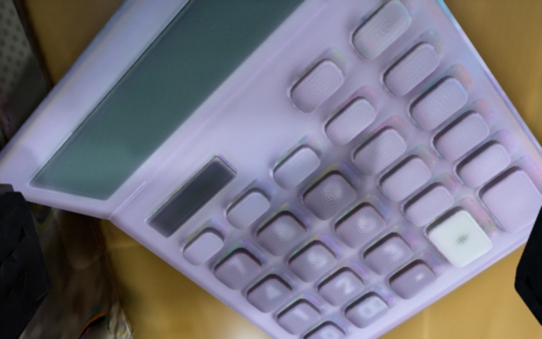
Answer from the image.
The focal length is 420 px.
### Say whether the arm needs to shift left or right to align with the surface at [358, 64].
Right

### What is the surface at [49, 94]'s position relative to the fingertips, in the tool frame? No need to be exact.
Left 2 in; up 1 in; forward 1 in

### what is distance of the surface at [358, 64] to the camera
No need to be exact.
4 in

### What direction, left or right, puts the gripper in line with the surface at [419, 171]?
Right

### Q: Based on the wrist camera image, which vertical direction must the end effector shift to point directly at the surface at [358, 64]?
Up

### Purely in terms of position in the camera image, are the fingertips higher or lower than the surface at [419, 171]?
Lower

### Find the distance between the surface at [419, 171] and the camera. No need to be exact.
5 in

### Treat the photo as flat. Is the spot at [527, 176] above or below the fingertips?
Above

